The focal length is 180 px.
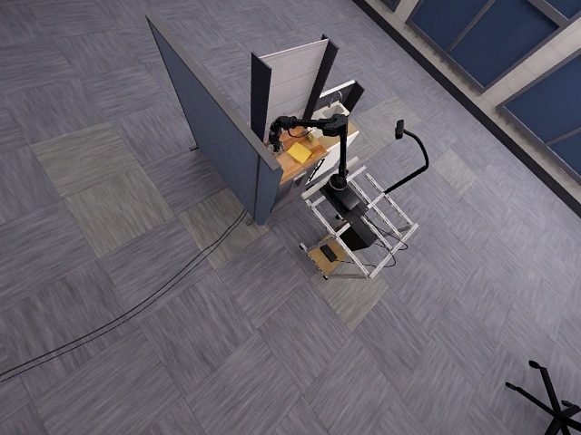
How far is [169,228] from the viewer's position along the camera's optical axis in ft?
4.207

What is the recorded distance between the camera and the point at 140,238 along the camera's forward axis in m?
1.223

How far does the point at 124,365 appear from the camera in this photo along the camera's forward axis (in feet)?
3.311

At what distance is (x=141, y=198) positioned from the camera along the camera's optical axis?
1.304 m

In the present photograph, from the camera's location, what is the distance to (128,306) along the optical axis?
3.591 ft

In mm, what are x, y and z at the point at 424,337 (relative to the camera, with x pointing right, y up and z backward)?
(1087, -976, -1438)

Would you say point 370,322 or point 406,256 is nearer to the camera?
point 370,322

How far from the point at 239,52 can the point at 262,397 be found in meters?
3.164

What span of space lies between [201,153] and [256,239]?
2.908ft

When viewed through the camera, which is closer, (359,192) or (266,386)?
(359,192)

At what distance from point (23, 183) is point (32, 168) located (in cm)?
12.0

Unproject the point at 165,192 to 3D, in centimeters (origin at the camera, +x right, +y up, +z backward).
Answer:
(-95.5, 19.1, -135.6)

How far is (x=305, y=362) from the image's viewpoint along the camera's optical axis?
1.205 m

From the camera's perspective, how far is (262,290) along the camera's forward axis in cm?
128.8

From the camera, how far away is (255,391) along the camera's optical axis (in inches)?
43.23

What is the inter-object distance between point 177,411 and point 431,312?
1942mm

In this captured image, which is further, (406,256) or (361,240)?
(406,256)
